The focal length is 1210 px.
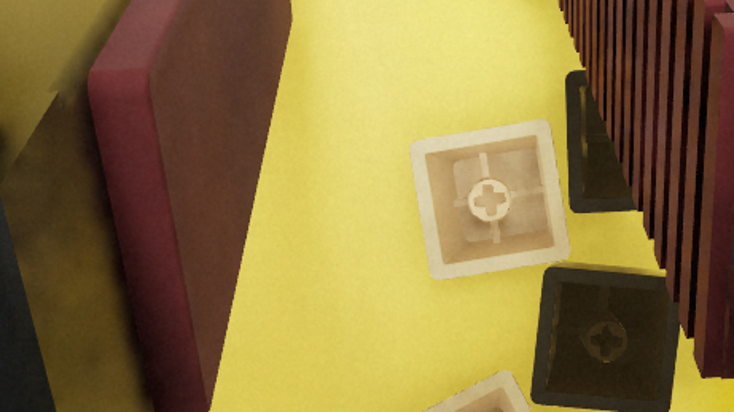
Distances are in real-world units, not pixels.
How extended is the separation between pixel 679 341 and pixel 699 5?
0.10 m

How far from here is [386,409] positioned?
0.16 meters

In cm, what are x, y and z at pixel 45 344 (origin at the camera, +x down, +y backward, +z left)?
(0.6, -5.1, 1.3)

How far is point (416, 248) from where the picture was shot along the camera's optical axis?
0.16m

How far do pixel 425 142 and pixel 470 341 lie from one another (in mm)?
29

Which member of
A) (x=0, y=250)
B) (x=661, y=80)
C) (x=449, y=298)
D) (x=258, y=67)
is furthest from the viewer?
(x=449, y=298)

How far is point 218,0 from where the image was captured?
0.08 metres

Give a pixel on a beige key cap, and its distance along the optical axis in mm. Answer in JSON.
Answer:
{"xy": [475, 229], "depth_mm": 159}

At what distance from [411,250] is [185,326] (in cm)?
9.6

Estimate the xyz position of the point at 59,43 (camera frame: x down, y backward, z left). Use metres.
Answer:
(-0.008, -0.062, 0.015)

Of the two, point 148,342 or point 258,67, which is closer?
point 148,342

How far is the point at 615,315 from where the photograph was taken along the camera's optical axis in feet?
0.52

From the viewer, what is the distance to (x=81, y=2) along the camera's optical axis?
6.8cm

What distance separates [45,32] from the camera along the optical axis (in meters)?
0.06

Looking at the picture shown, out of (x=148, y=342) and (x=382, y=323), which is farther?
(x=382, y=323)

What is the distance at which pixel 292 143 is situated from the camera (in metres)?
0.16

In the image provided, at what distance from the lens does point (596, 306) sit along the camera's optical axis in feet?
0.52
